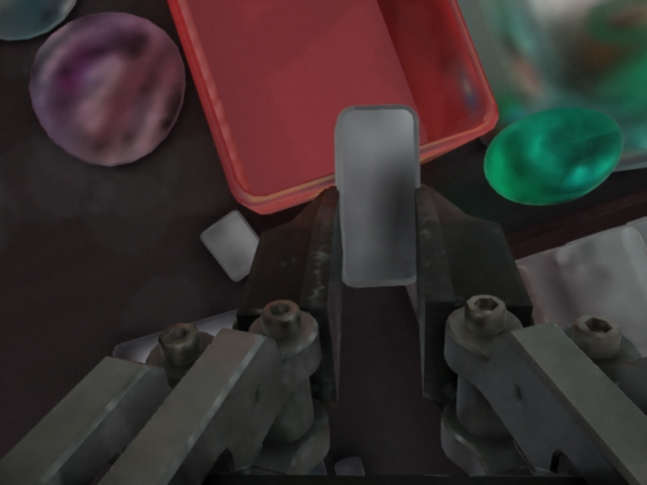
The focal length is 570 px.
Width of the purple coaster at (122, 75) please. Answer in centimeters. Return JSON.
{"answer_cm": 5.9}
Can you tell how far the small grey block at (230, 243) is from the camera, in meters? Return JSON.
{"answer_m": 0.211}
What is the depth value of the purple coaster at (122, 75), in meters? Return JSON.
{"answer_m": 0.223}
